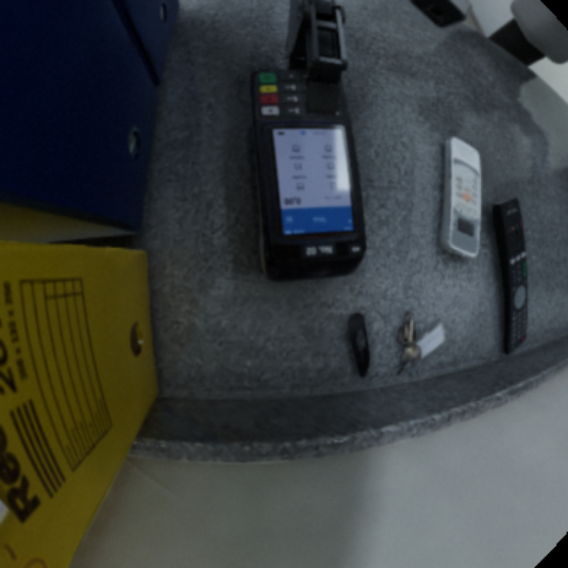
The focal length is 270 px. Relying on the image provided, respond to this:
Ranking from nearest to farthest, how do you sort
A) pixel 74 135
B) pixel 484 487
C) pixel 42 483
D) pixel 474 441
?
pixel 42 483 < pixel 74 135 < pixel 484 487 < pixel 474 441

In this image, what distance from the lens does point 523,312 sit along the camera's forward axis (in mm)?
278

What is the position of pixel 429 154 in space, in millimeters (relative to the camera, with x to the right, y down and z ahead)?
(165, -142, 250)

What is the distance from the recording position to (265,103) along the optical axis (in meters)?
0.159

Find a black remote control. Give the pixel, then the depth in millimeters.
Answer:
(509, 260), 259 millimeters

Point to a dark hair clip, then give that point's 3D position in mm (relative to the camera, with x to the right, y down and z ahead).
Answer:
(358,322), at (72, 37, 253)

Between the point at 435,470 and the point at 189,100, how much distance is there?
388 millimetres

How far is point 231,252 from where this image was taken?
232 mm

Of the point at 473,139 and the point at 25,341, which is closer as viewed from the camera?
the point at 25,341

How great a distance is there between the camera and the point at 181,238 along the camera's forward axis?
224 millimetres

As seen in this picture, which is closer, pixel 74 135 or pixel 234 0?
pixel 74 135

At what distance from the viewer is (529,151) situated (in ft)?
0.916

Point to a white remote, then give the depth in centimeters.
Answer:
(464, 171), 24.3 centimeters

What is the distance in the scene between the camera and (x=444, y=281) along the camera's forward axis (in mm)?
269

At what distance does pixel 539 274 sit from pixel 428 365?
26.9 centimetres

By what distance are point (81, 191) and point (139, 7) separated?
161 millimetres

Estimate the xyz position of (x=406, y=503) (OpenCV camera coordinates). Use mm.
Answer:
(87, 149, 131)

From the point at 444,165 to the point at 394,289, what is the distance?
0.156 metres

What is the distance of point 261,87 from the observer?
0.515 feet

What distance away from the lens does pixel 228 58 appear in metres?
0.207
